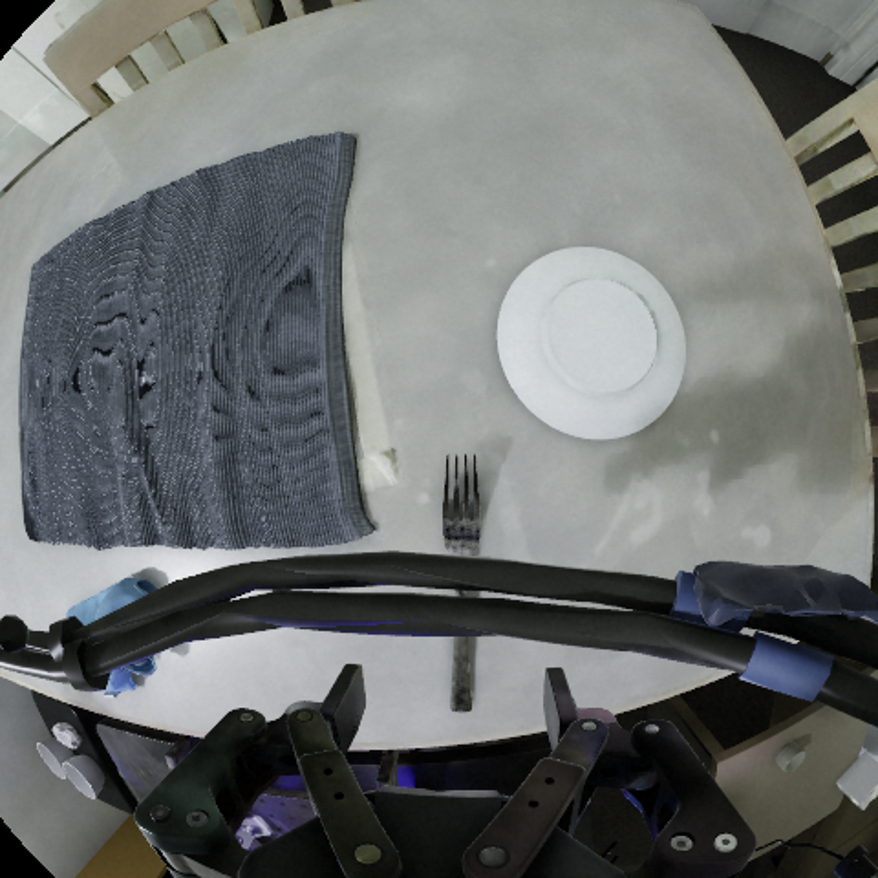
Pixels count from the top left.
What's the horizontal offset of the white plate at (x=558, y=315) from the tool tip in this view? (in centimeters) 6.2 cm to the right.
Horizontal and vertical move so the jaws point at the dark placemat at (x=247, y=412)? (in centimeters) 15.4 cm to the left, then 11.8 cm up.
What about the fork at (x=463, y=538), within 6 cm of the jaw tips? Answer yes or no. No.
Tool tip moves 20 cm along its heading. Still short of the dark placemat at (x=247, y=412) afterwards? Answer yes or no. No.
Do you need to move left to be aligned with the spot at (x=125, y=675)? Answer yes or no. Yes.
What's the sideways correction so the jaws line up with the spot at (x=361, y=233)? (in centimeters) 7.6 cm to the left.
Would moving the gripper 20 cm in its pointing direction leave it still before the white plate at (x=558, y=315)? Answer yes or no. No.
Which way to the spot at (x=503, y=760) from the tool tip, left or right? Right.
